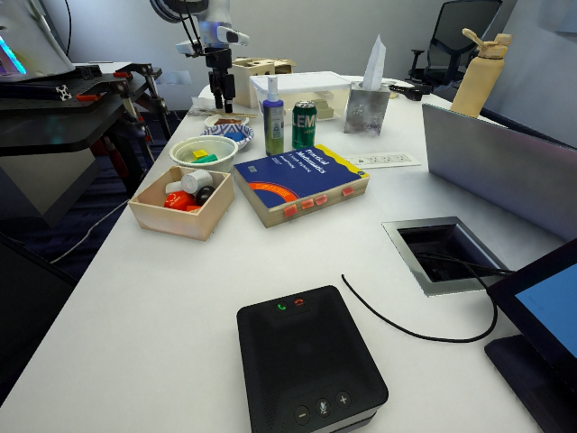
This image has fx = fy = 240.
Camera distance of the wooden box located at column 145, row 212?
~414 millimetres
The black box located at column 314, row 342 to the wooden box located at column 145, row 212, how far?
~347 millimetres
The silver laptop located at column 549, row 172 to the tissue box located at column 368, row 92, how far?
~484 millimetres
The point at column 48, row 218 is how far from the spray bottle located at column 275, row 129?
~1687 millimetres
How far does the camera sit from the tissue box located at column 368, row 92?
~706 millimetres
Estimate the depth separation of the spray bottle located at column 275, row 129 relative to the black box located at column 314, row 342.
~372 millimetres
